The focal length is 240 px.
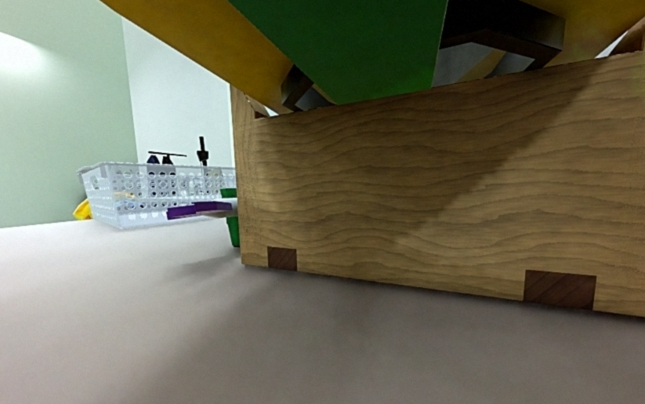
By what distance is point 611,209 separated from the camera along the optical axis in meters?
0.080

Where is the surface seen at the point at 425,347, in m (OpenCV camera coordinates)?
(0.027, 0.040, 0.065)

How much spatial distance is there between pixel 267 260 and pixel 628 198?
13.2 cm

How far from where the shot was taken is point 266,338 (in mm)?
67

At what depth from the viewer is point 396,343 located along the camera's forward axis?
0.216ft

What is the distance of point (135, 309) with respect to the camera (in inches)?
3.24

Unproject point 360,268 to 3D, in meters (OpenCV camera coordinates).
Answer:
(0.016, 0.031, 0.107)

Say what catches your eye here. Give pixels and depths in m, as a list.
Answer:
- white plastic basket (106, 198): 0.274 m

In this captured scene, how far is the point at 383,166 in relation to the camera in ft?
0.333

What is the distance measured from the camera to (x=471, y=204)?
9.2cm

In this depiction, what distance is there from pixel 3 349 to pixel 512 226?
0.163 metres

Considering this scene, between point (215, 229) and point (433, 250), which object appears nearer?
point (433, 250)

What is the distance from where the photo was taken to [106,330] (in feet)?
0.227

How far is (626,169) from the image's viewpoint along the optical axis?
0.079 m

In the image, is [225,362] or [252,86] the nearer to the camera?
[225,362]

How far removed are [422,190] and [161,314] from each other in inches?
4.24

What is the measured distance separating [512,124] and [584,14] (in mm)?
28

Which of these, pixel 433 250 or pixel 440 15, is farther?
pixel 433 250
